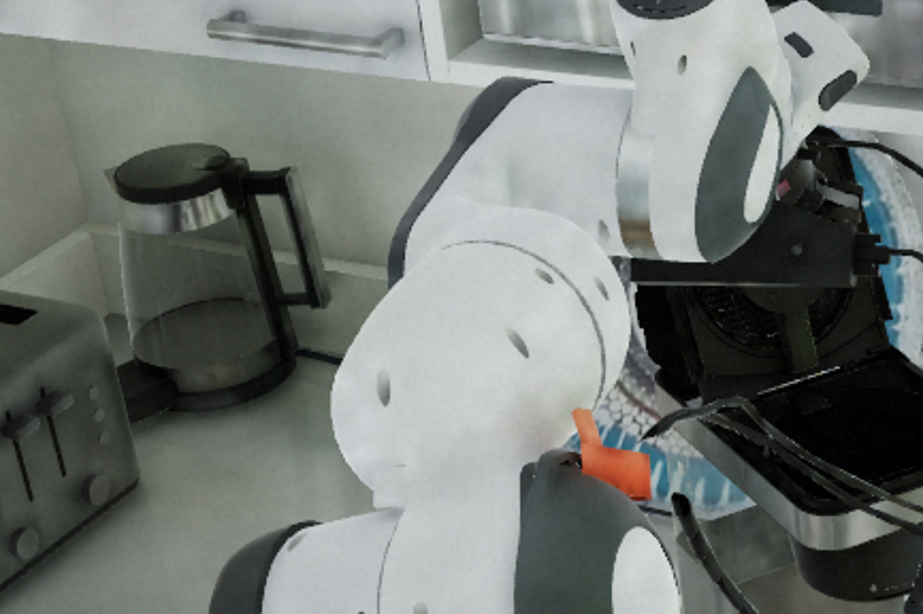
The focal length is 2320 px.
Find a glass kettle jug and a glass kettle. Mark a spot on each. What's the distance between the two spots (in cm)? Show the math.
Glass kettle jug: at (235, 299), depth ≈ 243.0 cm
Glass kettle: at (252, 389), depth ≈ 247.1 cm
Difference in the image plane ≈ 9.2 cm
Depth difference = 247.1 - 243.0 = 4.1 cm
Distance = √(difference in the image plane² + depth difference²) = √(9.2² + 4.1²) = 10.1 cm
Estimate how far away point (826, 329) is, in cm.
169.1
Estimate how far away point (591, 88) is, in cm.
132.6
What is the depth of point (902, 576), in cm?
163.3
